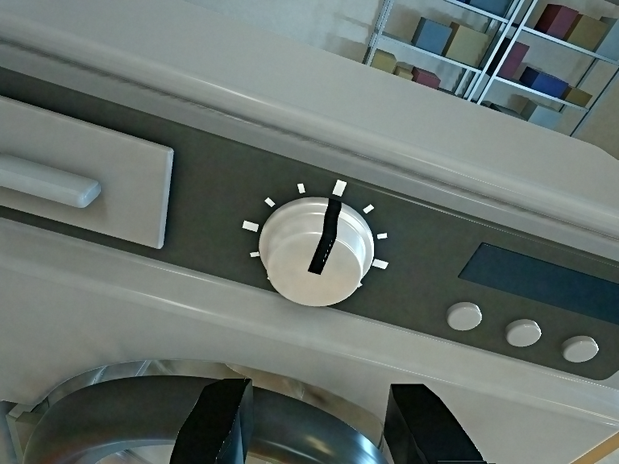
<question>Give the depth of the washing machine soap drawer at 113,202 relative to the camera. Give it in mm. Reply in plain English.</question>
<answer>The distance between the lens and the washing machine soap drawer at 113,202 is 161 mm.</answer>
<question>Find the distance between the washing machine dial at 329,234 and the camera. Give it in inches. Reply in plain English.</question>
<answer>From the lens, the washing machine dial at 329,234 is about 5.7 in away.</answer>
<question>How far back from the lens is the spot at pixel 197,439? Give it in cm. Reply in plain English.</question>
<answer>The camera is separated from the spot at pixel 197,439 by 10.7 cm.</answer>
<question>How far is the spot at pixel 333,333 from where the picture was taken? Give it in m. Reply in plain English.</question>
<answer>The range from the camera to the spot at pixel 333,333 is 0.192 m.</answer>
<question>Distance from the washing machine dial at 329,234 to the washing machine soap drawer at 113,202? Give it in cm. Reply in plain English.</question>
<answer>The washing machine dial at 329,234 lies at a distance from the washing machine soap drawer at 113,202 of about 9.2 cm.</answer>
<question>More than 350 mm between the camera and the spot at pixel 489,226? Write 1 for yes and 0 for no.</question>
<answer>0</answer>
